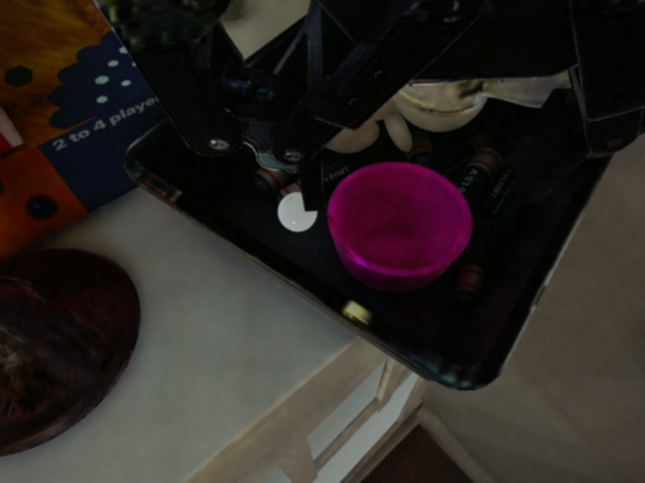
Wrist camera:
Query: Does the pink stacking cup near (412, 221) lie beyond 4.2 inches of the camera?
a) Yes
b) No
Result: a)
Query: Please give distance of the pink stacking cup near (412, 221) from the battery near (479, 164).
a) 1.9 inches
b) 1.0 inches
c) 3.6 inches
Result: a)
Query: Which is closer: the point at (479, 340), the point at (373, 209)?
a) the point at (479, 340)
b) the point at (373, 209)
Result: a)
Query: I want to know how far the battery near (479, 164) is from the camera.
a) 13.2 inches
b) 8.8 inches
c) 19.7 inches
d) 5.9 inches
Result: b)
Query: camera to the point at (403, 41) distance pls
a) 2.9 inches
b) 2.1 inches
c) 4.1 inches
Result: a)
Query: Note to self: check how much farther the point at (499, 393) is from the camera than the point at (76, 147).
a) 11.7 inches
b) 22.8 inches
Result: b)
